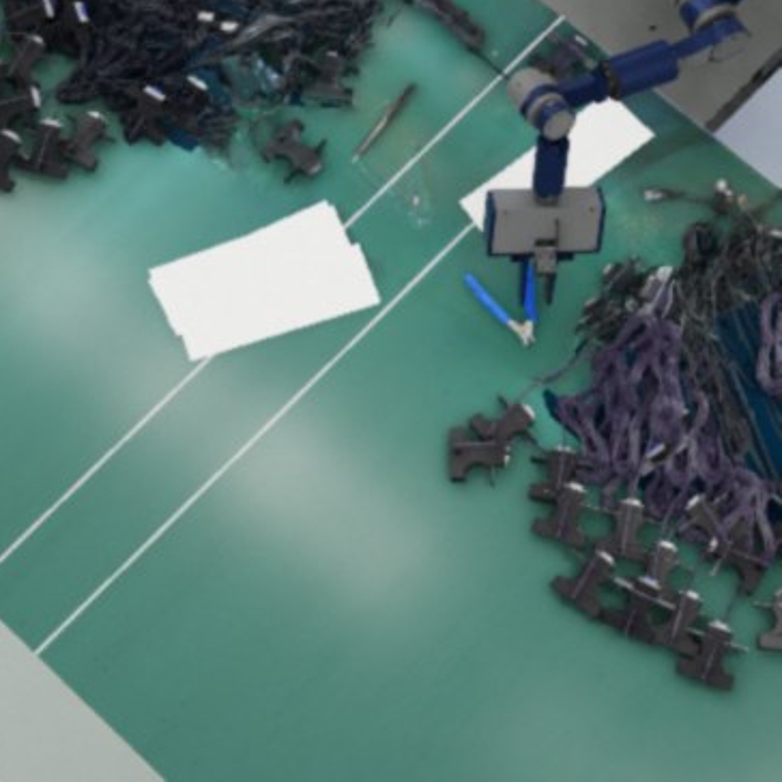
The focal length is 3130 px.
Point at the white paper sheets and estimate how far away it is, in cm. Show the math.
Position in the image: (278, 258)
Endpoints: (163, 307), (341, 227)
Apparent size = √((341 - 163)² + (307 - 227)²) = 195 px
Actual size ≈ 27.7 cm
Distance = focal length · actual size / apparent size = 3130 · 27.7 / 195 = 444.6 cm
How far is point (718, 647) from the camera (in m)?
4.079
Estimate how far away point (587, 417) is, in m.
4.236
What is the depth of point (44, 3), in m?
4.557
